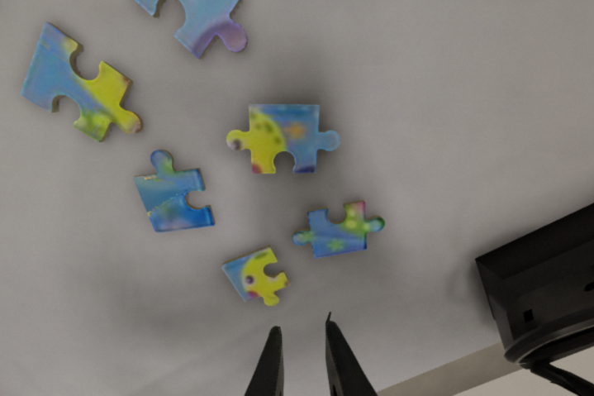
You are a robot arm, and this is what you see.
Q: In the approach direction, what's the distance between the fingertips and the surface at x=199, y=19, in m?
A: ~0.034 m
